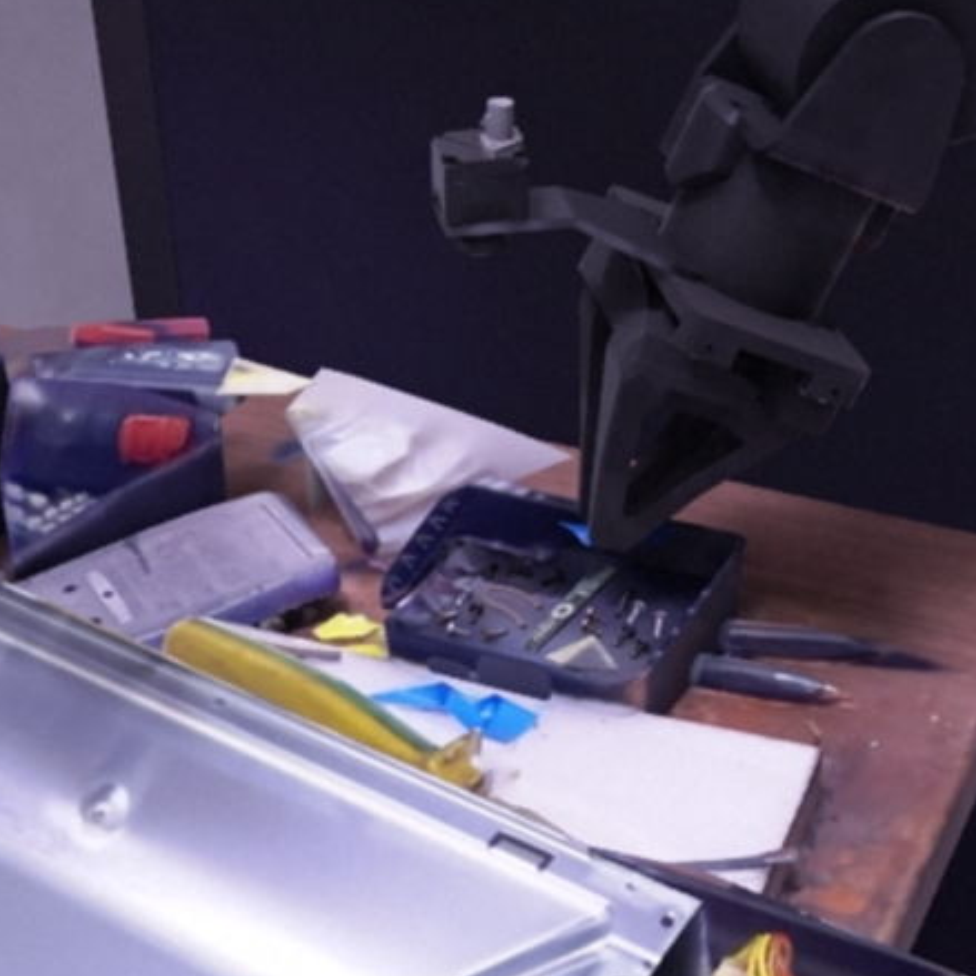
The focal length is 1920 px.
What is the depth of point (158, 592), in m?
0.67
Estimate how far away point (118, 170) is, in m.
0.92
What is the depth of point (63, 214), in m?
1.47
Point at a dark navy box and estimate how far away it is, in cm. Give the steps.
Pixel: (143, 479)
Opposite edges: (0, 482), (222, 444)
Size in the image = √((222 - 0)² + (482 - 444)²) = 225 px
Physical size ≈ 7.9 cm
Depth = focal length · physical size / size in the image = 1920 · 7.9 / 225 = 67.4 cm
